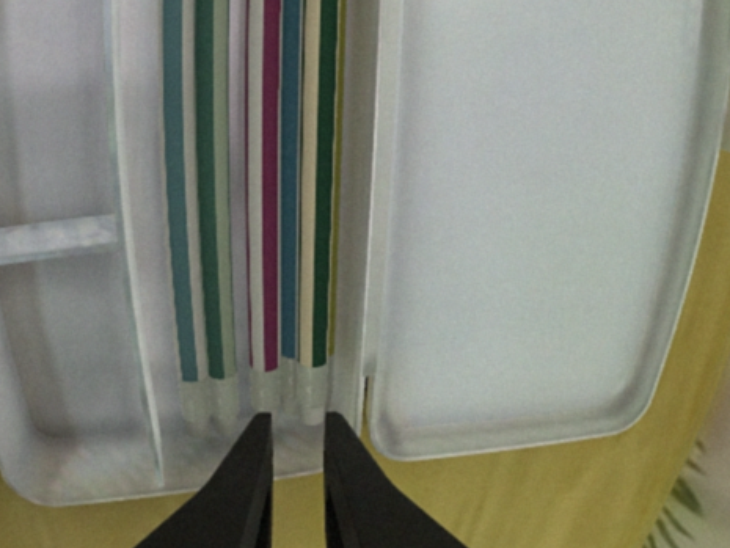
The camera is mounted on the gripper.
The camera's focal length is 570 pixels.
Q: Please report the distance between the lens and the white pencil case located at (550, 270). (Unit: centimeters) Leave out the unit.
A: 14.0
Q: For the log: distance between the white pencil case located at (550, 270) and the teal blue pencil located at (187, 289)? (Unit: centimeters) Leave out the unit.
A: 8.9
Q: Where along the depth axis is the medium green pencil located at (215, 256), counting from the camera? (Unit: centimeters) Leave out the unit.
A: 12.3
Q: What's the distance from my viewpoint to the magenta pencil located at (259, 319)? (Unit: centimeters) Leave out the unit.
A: 13.2
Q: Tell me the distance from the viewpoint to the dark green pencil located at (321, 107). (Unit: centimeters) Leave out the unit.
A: 11.2
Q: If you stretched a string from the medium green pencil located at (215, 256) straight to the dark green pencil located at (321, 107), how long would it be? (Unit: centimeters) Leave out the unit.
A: 4.0
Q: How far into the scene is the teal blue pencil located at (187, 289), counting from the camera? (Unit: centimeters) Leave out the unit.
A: 12.3
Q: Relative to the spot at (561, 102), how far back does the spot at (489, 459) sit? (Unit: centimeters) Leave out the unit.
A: 7.0
